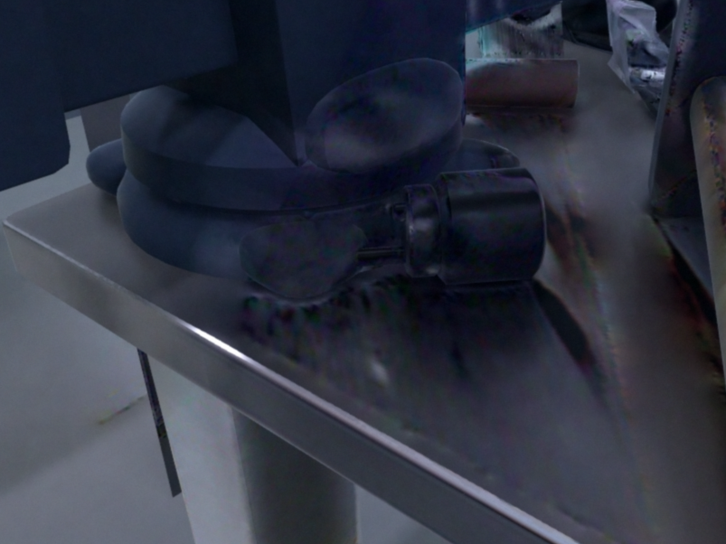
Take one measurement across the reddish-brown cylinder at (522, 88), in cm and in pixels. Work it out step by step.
Real size ≈ 3.3 cm
Endpoints: (522, 58), (522, 107)
Apparent size = 107 - 58 = 49 px
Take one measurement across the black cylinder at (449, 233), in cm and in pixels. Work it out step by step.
Real size ≈ 4.9 cm
Endpoints: (445, 172), (453, 284)
Apparent size = sqrt((453 - 445)^2 + (284 - 172)^2) = 112 px
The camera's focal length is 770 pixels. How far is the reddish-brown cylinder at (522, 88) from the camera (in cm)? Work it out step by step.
Distance = focal length * real size / apparent size = 770 * 3.3 / 49 = 51.9 cm
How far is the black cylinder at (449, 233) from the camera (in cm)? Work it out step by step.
Distance = focal length * real size / apparent size = 770 * 4.9 / 112 = 33.7 cm
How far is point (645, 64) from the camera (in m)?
0.568
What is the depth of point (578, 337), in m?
0.320
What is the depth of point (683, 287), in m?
0.349
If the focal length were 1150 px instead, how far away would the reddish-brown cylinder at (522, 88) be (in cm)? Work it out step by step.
Distance = focal length * real size / apparent size = 1150 * 3.3 / 49 = 77.4 cm
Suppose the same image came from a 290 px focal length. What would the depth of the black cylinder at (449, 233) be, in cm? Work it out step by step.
Distance = focal length * real size / apparent size = 290 * 4.9 / 112 = 12.7 cm
